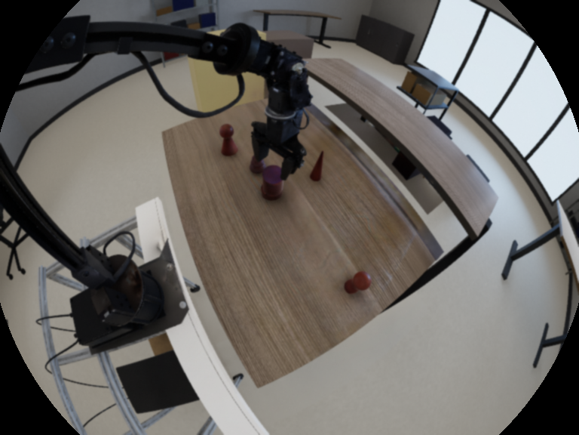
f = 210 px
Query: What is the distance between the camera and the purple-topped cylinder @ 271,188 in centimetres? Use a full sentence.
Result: Along the camera's viewing axis, the purple-topped cylinder @ 271,188 is 35.1 cm out.
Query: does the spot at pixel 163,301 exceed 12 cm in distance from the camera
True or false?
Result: True
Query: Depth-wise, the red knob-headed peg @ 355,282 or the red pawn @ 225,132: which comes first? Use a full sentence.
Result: When the red knob-headed peg @ 355,282 and the red pawn @ 225,132 are compared by distance to the camera, the closer is the red knob-headed peg.
